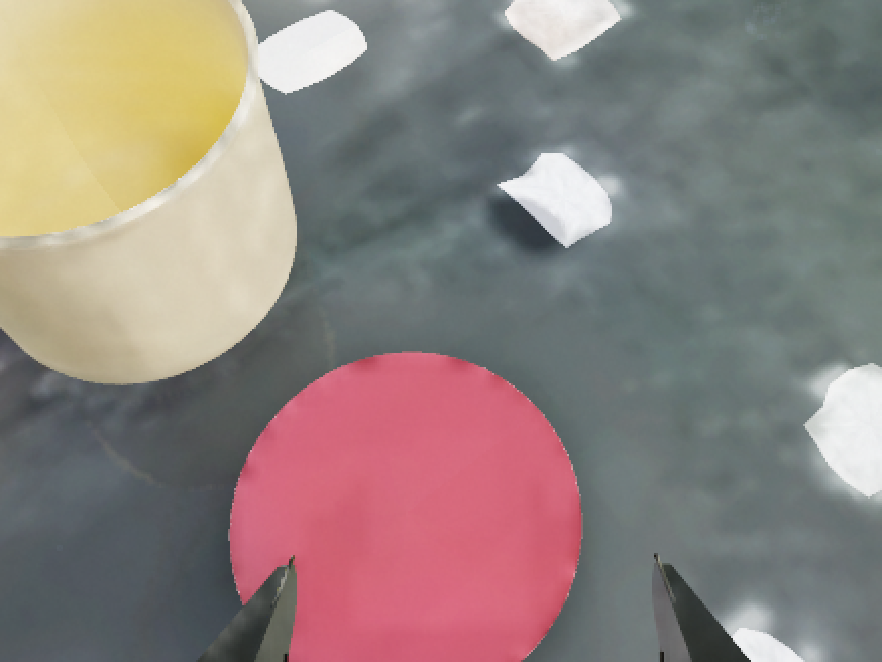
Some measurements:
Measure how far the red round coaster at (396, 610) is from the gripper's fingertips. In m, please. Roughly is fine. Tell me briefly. The fingertips are 0.13 meters from the red round coaster.
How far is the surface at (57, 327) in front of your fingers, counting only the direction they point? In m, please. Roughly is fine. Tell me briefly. 0.11 meters more.
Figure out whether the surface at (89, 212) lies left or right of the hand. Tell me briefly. From what I can see, left.
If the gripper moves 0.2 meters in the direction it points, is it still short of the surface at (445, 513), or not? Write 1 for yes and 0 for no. 0
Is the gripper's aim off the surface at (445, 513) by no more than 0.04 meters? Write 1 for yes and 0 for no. 0
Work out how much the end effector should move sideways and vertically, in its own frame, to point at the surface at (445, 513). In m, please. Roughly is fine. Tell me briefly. You'd move 0.01 meters to the left and 0.07 meters down.
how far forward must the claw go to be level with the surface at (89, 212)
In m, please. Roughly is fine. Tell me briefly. Looks like 0.18 meters.
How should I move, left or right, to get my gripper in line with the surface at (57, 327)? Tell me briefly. Left!
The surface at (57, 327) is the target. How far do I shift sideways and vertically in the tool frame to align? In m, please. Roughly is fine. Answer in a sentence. Move the gripper 0.10 meters to the left and 0.02 meters down.
